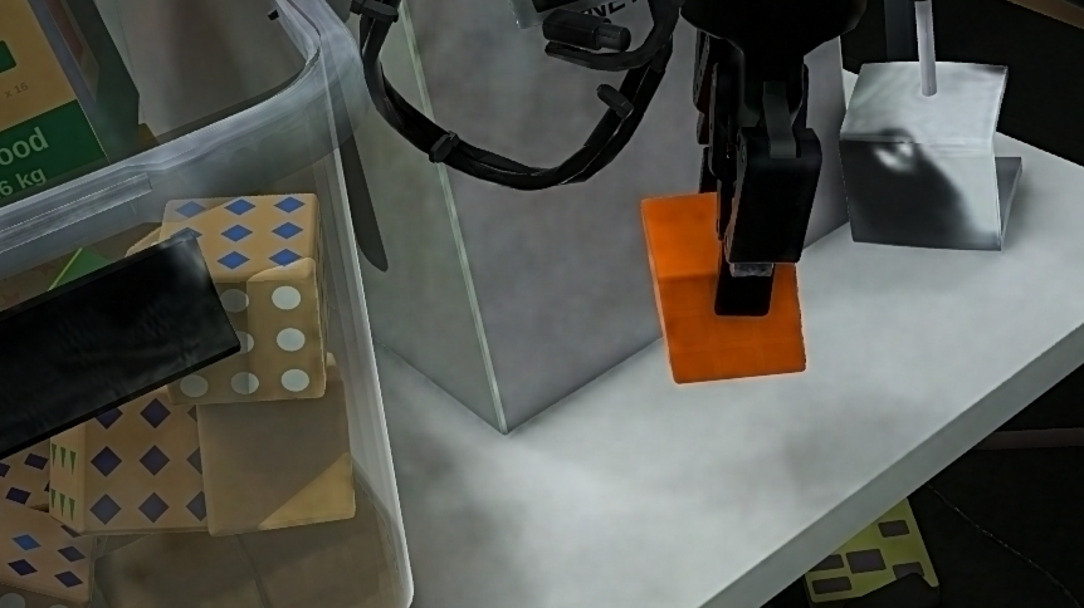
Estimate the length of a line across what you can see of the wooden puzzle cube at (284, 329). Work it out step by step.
Actual size ≈ 2.6 cm
Edges: (248, 330), (321, 328)
Size in the image = √((321 - 248)² + (330 - 328)²) = 73 px
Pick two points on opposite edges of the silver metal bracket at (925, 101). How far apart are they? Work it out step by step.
Actual size ≈ 7.6 cm
Edges: (850, 100), (1000, 103)
Size in the image = √((1000 - 850)² + (103 - 100)²) = 150 px
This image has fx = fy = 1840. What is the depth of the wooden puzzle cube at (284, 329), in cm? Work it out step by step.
Depth = focal length × actual size / size in the image = 1840 × 2.6 / 73 = 65.5 cm
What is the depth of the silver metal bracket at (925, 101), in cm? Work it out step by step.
Depth = focal length × actual size / size in the image = 1840 × 7.6 / 150 = 93.2 cm
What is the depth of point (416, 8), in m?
0.743
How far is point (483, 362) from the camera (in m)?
0.843
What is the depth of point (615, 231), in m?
0.862
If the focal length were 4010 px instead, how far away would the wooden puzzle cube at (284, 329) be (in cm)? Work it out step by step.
Depth = focal length × actual size / size in the image = 4010 × 2.6 / 73 = 142.8 cm
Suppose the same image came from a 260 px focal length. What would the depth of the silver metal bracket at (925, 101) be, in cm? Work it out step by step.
Depth = focal length × actual size / size in the image = 260 × 7.6 / 150 = 13.2 cm
